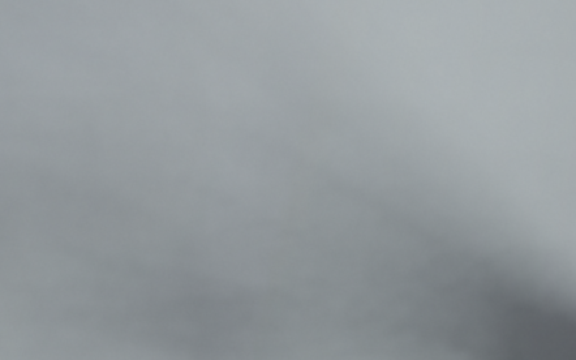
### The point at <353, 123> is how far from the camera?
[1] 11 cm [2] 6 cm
1

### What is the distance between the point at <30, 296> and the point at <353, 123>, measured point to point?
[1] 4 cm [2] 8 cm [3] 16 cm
1

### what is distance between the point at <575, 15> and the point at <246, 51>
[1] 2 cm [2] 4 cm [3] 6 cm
2

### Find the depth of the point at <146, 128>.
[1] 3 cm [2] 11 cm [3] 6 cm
2

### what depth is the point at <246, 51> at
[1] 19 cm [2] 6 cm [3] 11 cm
3

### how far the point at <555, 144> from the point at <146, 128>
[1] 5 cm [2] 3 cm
1

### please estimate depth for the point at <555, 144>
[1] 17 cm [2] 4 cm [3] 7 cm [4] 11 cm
4

